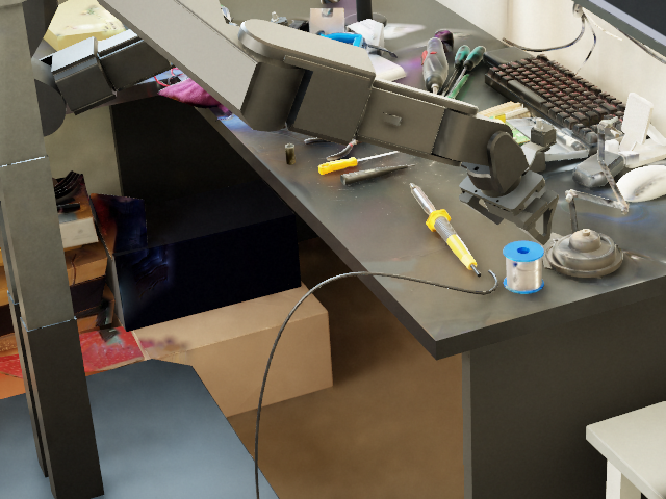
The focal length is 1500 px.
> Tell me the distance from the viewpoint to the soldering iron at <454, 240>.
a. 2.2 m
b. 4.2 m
a
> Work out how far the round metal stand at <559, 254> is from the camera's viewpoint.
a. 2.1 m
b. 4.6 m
a
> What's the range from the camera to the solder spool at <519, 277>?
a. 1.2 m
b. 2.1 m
b
